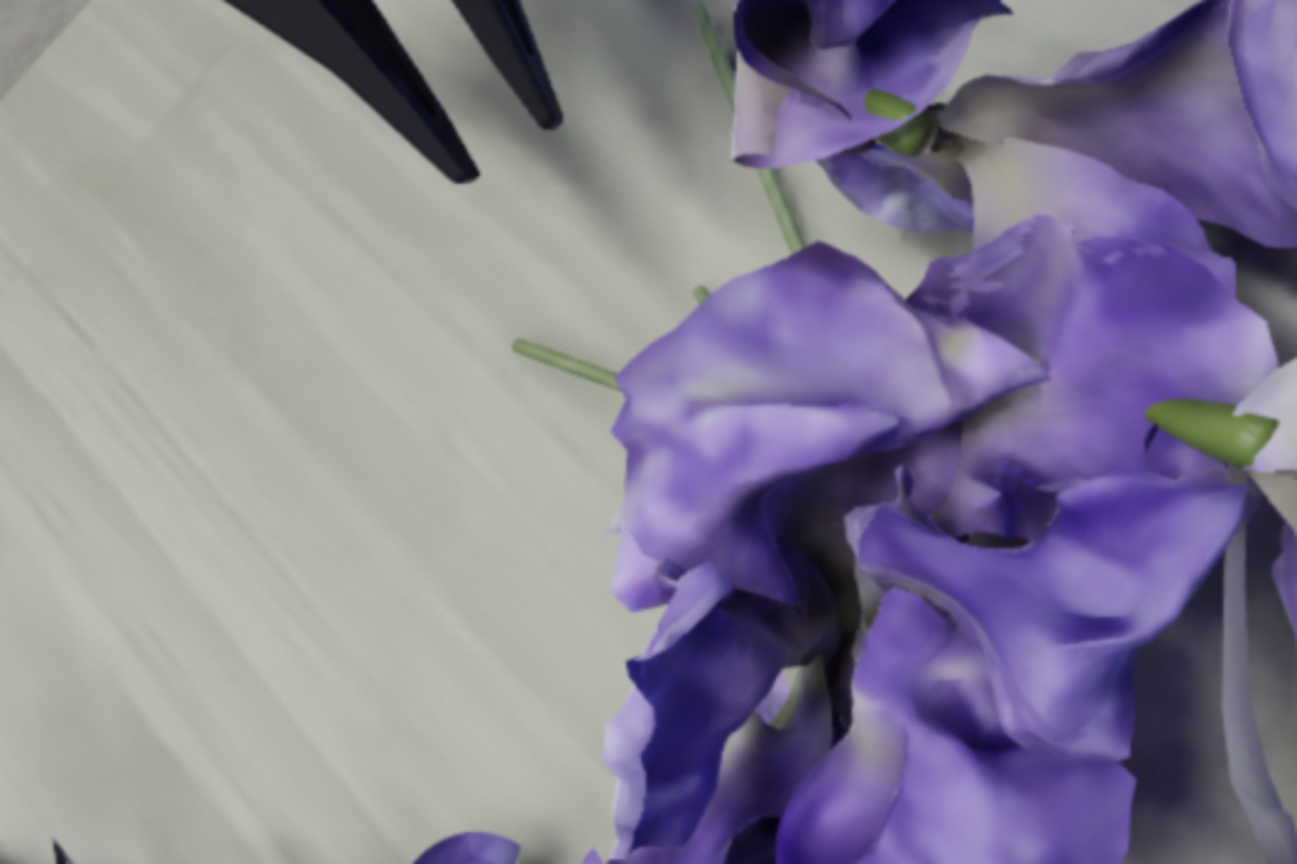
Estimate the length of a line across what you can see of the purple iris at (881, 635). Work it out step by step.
Physical span: about 8.3 cm
Edge pixels: (609, 590), (1132, 677)
Apparent span = sqrt((1132 - 609)^2 + (677 - 590)^2) = 530 px
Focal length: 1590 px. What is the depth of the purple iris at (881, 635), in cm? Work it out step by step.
Depth = focal length * physical span / apparent span = 1590 * 8.3 / 530 = 24.9 cm
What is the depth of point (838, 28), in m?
0.280
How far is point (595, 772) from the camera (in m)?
0.357
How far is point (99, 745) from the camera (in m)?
0.415
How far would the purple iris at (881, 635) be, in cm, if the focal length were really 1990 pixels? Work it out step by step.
Depth = focal length * physical span / apparent span = 1990 * 8.3 / 530 = 31.2 cm
